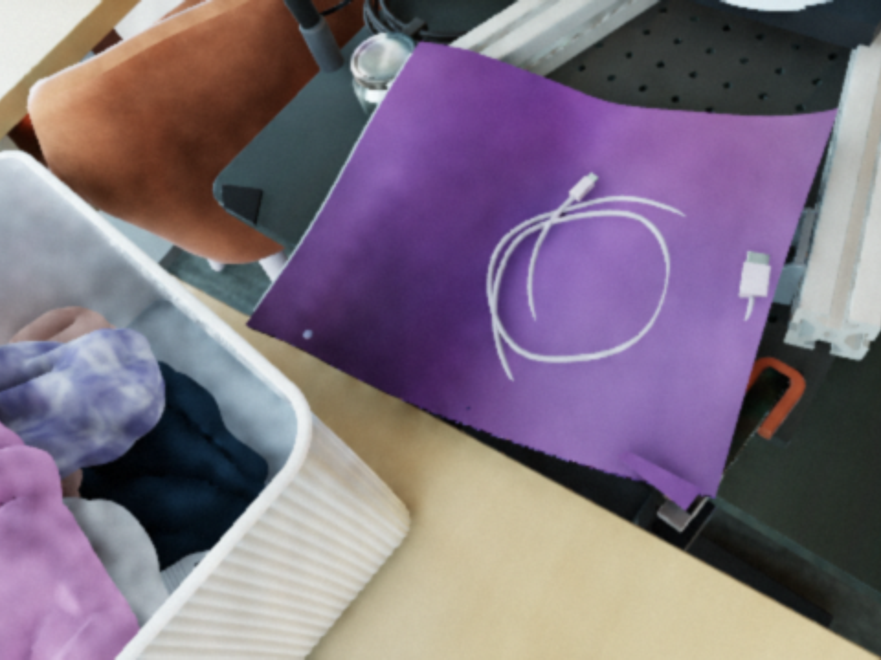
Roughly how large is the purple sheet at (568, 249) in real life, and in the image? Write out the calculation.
Real size ≈ 27.0 cm
Endpoints: (337, 176), (768, 312)
Size in the image = √((768 - 337)² + (312 - 176)²) = 452 px
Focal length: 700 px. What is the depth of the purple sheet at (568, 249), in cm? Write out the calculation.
Distance = focal length · real size / size in the image = 700 · 27.0 / 452 = 41.8 cm
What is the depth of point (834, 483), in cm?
36.1
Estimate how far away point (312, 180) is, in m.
0.531
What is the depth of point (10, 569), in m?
0.277
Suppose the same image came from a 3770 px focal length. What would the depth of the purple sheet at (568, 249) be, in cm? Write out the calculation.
Distance = focal length · real size / size in the image = 3770 · 27.0 / 452 = 225.2 cm
